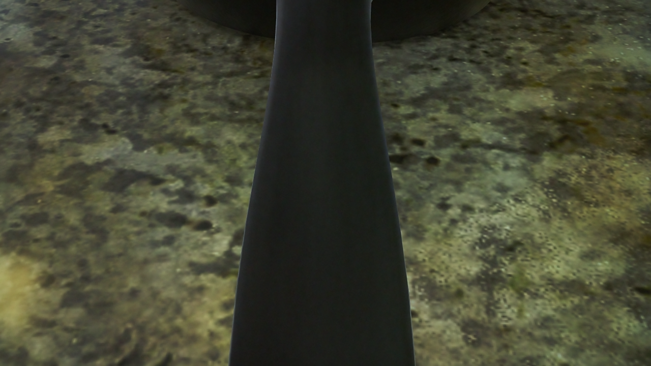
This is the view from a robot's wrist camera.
### Depth estimate for the spot at pixel (420,0), please.
0.228 metres

### Out of the spot at pixel (149,10) and the spot at pixel (288,5), which one is the farther away?
The spot at pixel (149,10)

### Need the closer of the spot at pixel (501,227) and the spot at pixel (427,87) to the camera.
The spot at pixel (501,227)

### Farther one, the spot at pixel (604,13) or the spot at pixel (225,253)?
The spot at pixel (604,13)

### The spot at pixel (420,0) is how far from the spot at pixel (604,13)?
0.081 metres

